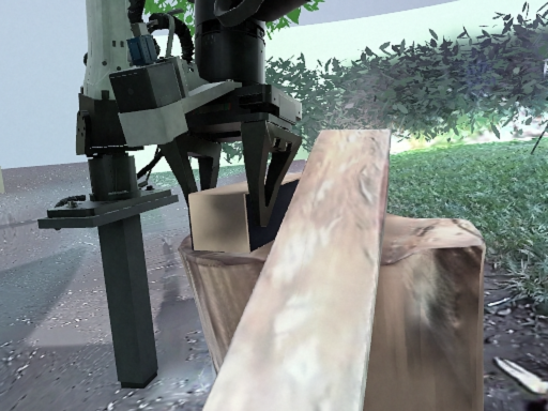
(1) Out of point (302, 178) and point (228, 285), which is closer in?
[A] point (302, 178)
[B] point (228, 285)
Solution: [B] point (228, 285)
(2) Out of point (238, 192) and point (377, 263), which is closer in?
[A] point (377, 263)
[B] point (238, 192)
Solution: [A] point (377, 263)
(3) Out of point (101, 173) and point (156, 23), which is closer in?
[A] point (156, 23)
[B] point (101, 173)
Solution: [A] point (156, 23)
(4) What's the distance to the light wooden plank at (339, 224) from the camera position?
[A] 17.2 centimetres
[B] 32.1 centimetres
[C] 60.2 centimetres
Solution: [B] 32.1 centimetres
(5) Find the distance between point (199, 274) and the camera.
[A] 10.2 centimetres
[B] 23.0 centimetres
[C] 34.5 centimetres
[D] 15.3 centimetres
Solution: [C] 34.5 centimetres
